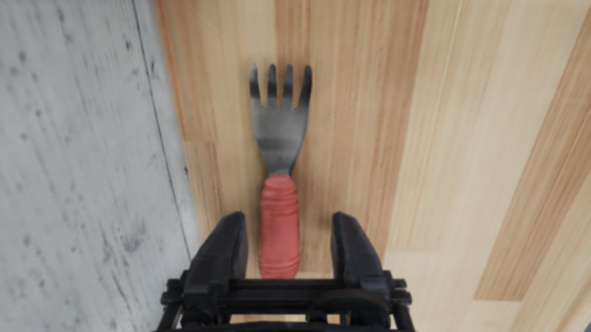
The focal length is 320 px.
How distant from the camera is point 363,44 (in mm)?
131

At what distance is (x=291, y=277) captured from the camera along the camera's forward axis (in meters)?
0.18

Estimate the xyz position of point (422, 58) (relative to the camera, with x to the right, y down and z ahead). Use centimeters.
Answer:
(5.3, -4.5, 13.3)

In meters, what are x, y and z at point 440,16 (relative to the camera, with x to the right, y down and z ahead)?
(0.057, -0.059, 0.125)

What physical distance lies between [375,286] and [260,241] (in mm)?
69

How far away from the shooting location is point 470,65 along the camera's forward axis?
13.3 centimetres

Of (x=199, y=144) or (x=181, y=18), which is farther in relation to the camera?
(x=199, y=144)

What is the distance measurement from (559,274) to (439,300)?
69 millimetres

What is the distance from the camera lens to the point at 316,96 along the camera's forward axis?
0.469 feet

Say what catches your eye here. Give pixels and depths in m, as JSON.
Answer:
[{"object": "fork", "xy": [275, 144], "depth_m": 0.152}]

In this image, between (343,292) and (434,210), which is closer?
(343,292)

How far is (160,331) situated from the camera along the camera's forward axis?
0.363 feet

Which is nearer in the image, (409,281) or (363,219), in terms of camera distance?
(363,219)

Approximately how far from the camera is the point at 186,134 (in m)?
0.16

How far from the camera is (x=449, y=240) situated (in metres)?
0.18

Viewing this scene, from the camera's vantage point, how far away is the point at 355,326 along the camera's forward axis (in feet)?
0.36

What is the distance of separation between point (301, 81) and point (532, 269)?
17.5 centimetres

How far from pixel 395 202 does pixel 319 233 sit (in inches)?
1.82
